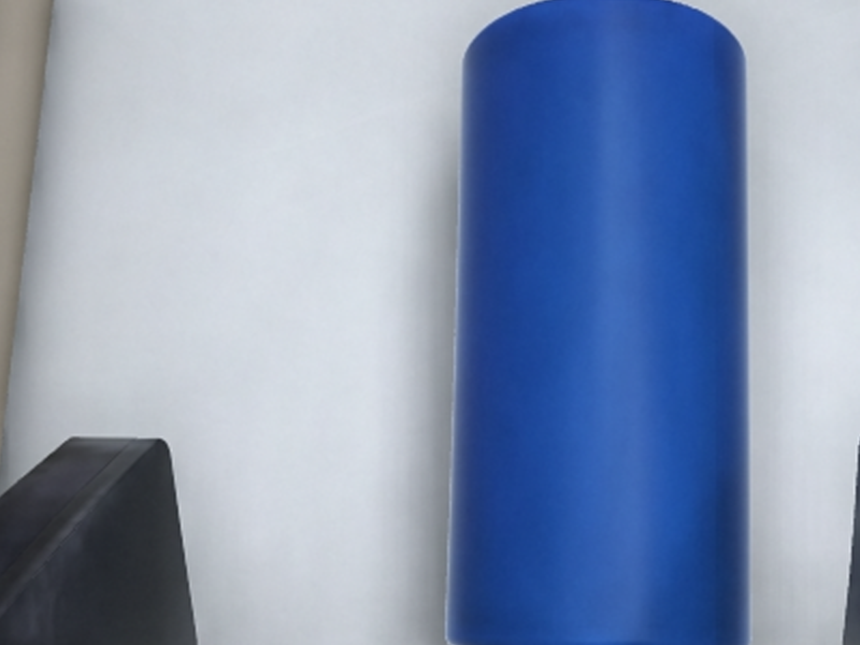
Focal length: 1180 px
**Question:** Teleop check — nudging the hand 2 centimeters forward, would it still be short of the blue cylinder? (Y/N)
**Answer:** N.

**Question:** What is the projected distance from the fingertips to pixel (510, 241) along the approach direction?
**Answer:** Along the tool axis, pixel (510, 241) sits beyond the tool tip by 1.9 centimeters.

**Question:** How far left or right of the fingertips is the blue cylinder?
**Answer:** The left/right gap between the gripper fingers and the blue cylinder measures 0.9 centimeters right.

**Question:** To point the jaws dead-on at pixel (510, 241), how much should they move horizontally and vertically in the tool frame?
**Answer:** Pointing the fingers straight at pixel (510, 241) calls for a shift of 0.2 centimeters left and 2.1 centimeters up.

